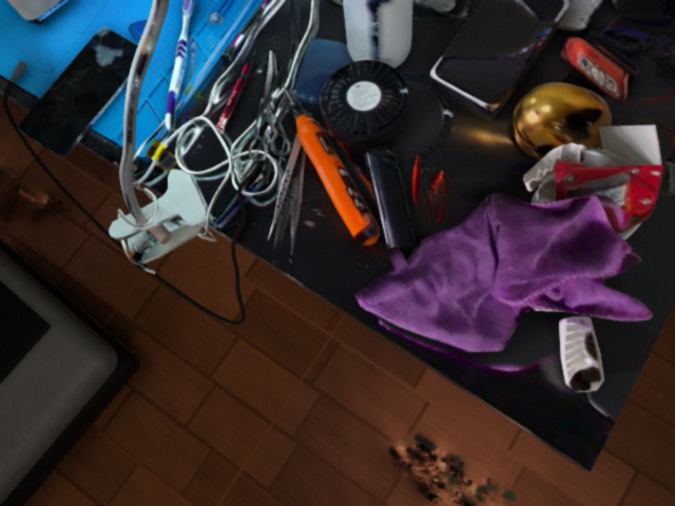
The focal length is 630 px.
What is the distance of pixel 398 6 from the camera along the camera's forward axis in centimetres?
62.0

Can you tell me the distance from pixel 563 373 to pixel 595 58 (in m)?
0.33

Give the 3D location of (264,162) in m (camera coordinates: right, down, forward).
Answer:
(-0.081, -0.099, 0.688)

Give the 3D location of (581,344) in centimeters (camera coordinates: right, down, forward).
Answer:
(21.9, 8.2, 56.1)

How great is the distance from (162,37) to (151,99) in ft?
0.28

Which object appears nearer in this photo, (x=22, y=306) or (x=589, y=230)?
(x=589, y=230)

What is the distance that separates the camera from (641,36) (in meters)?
0.69

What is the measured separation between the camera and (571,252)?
564 millimetres

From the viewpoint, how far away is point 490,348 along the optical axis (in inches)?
23.34

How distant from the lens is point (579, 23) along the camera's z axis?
2.270ft

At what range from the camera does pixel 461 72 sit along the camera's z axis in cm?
67.1

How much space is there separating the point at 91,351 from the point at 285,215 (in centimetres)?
72.5

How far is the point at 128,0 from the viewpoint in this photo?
2.548 ft

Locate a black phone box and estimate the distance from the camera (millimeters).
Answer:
(502, 56), 671 millimeters

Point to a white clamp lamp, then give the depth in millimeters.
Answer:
(158, 239), 690 millimeters

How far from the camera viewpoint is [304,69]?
721 mm

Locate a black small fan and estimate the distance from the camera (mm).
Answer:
(383, 94), 663 mm

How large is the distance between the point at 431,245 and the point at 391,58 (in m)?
0.22

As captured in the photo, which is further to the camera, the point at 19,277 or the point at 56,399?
the point at 19,277

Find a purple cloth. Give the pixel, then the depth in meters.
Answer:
(519, 269), 0.590 meters
